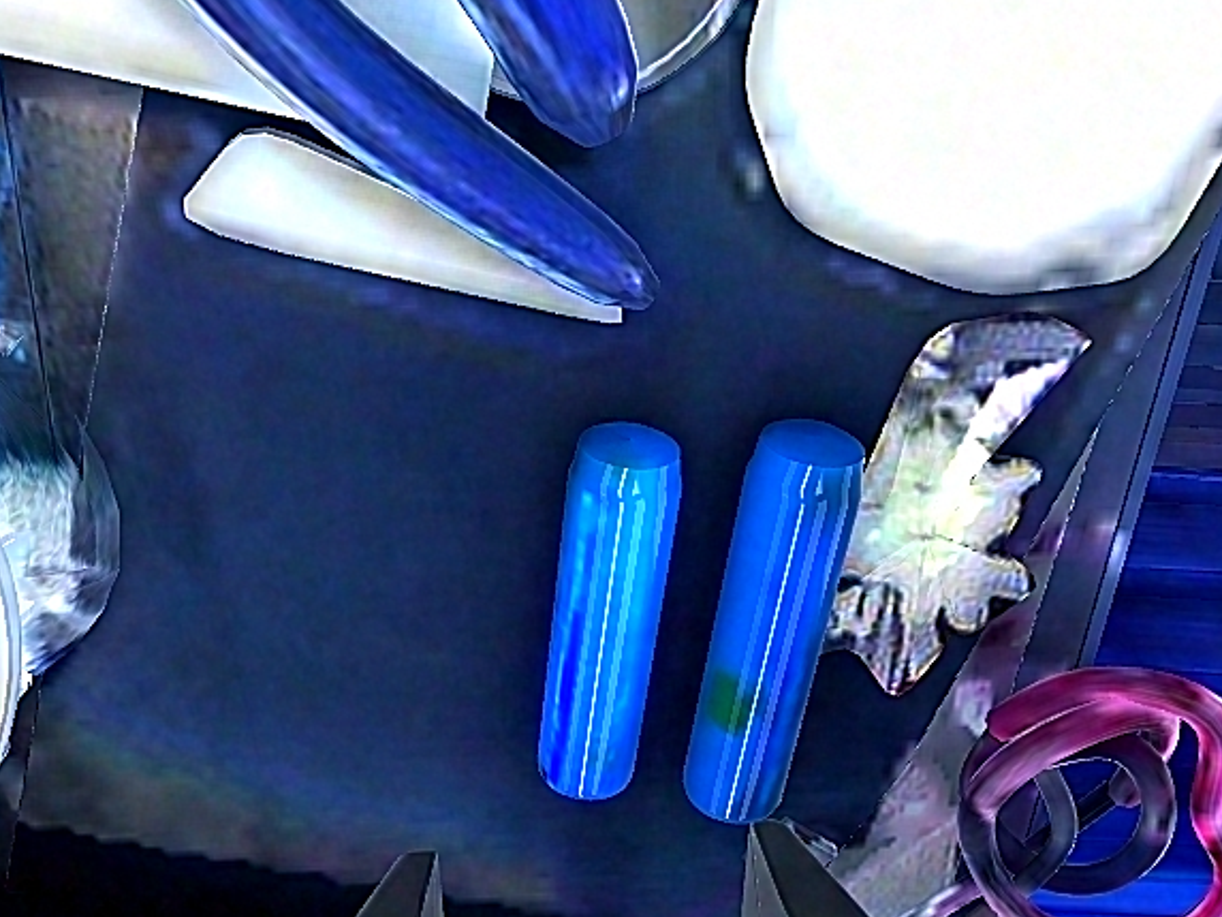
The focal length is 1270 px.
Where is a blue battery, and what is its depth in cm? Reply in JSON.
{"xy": [797, 558], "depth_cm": 15.2}
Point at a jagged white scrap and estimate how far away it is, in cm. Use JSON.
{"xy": [919, 464], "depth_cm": 15.8}
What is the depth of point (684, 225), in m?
0.14
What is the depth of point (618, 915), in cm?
20.6
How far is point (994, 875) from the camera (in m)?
0.16
